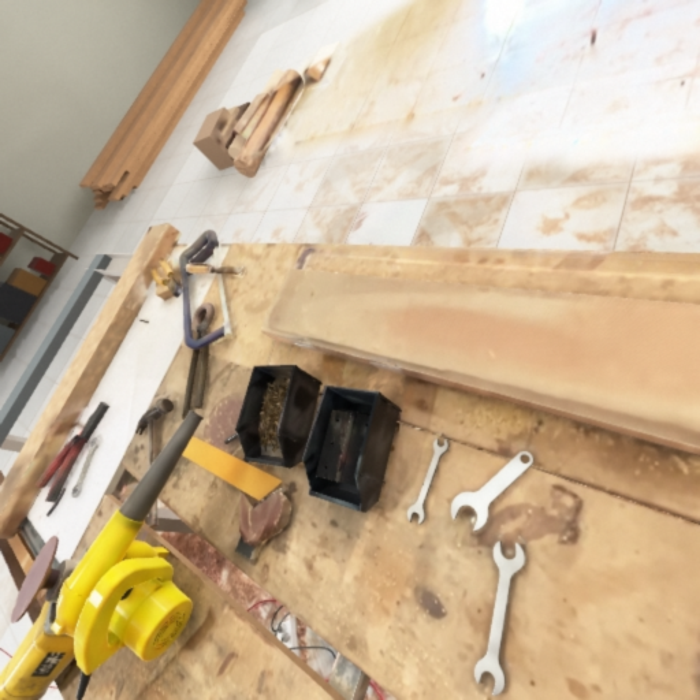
the spot at pixel (44, 429) z distance from camera (cm)	98.2
the spot at pixel (435, 587) distance to camera (cm)	44.6
the yellow air blower at (142, 613) depth (from camera) (cm)	53.5
camera proximity the spot at pixel (453, 643) vs the spot at pixel (677, 654)	spot at pixel (677, 654)
the spot at pixel (90, 513) range from camera (cm)	83.1
